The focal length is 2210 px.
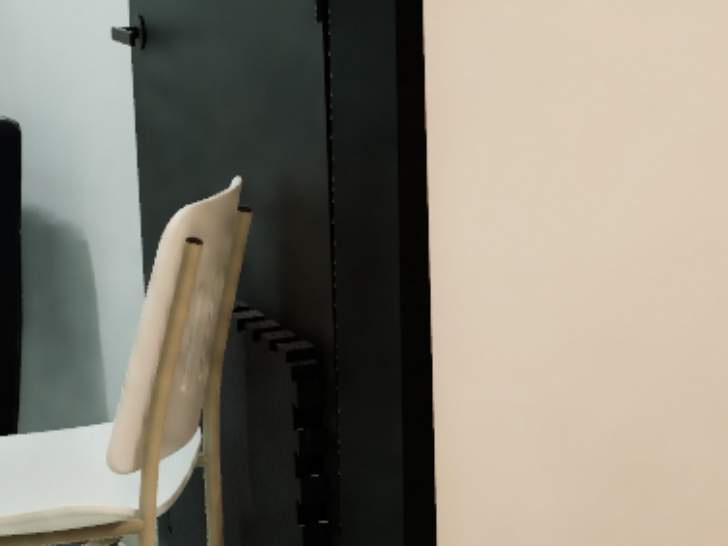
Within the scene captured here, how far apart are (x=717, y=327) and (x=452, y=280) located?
38.9 centimetres

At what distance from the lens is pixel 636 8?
2593mm

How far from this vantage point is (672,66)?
8.636ft

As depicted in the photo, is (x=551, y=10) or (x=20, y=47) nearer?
(x=551, y=10)

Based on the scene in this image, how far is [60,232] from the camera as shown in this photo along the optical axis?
3.924 metres

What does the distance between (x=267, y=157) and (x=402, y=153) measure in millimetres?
388

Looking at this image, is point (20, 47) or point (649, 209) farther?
point (20, 47)

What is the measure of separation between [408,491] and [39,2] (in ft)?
5.382

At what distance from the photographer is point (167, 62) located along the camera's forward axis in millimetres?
3160

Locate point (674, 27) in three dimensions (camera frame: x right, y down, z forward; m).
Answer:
(0.368, -0.290, 2.624)

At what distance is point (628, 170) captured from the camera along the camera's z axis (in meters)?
2.629

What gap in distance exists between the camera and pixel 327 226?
8.612 ft

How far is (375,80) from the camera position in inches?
97.38

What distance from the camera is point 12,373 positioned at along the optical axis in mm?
3745

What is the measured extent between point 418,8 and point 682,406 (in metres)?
0.641

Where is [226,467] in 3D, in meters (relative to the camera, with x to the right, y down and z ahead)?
(-0.185, 0.263, 2.975)
